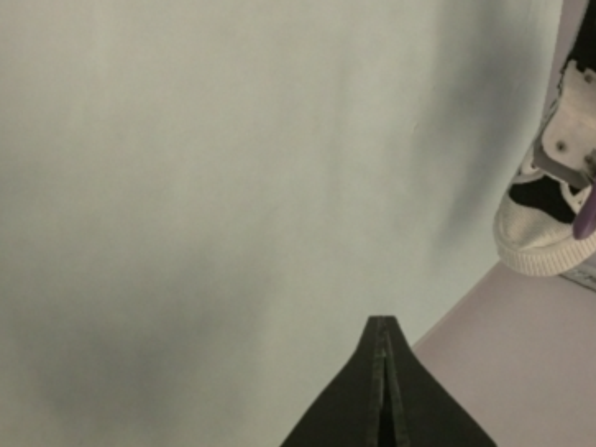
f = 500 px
Along the gripper's pointing direction, how far is the fingertip plane from the spot at (595, 12)?
17.0 centimetres.

Along the gripper's pointing direction, how far is the fingertip plane from the spot at (531, 222)?
22.7 centimetres.

What lateral and vertical jog brings the TCP onto the line toward the spot at (595, 12)?
Right: 15.4 centimetres / up: 14.6 centimetres.

